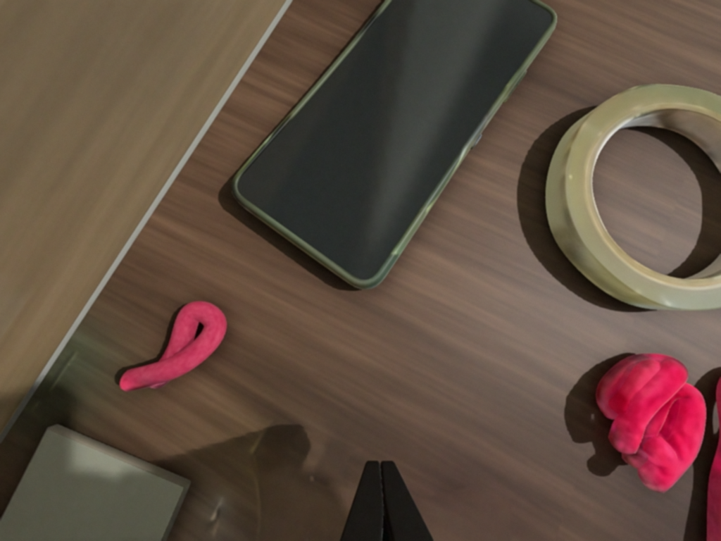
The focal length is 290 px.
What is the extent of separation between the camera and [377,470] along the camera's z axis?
0.08m

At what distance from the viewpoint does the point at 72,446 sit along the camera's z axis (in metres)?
0.11

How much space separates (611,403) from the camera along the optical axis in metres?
0.11

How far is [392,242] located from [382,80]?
7.7 centimetres

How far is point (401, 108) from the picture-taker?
12.9cm

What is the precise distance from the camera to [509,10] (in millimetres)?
138

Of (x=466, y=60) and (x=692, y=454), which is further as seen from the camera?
(x=466, y=60)

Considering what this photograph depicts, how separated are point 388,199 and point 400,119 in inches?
1.51

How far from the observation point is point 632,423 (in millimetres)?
105

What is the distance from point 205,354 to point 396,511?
0.09 m

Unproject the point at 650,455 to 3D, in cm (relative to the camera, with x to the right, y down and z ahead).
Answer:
(10.8, 6.9, 10.7)

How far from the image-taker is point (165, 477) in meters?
0.11

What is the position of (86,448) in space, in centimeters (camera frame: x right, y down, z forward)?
(-10.7, 7.0, 11.2)

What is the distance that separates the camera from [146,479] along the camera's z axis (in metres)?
0.11

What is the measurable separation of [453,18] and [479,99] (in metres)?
0.04

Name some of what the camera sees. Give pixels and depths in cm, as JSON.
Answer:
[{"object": "black phone", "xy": [404, 121], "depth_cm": 12.8}]
